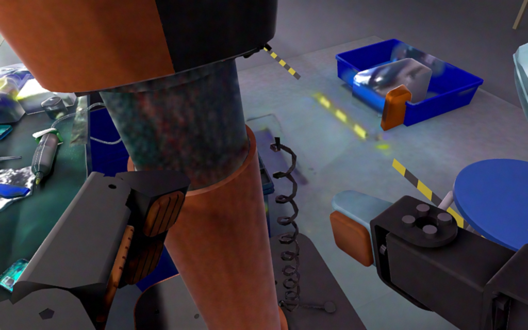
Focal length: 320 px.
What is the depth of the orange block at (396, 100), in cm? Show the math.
True span ≈ 23.9 cm
Edges: (390, 128), (401, 84)
Span in pixels = √((401 - 390)² + (128 - 84)²) = 45 px
Distance = focal length · true span / span in pixels = 320 · 23.9 / 45 = 170.0 cm
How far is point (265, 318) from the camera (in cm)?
59.5
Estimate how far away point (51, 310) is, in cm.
6.3
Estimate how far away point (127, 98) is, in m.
0.270
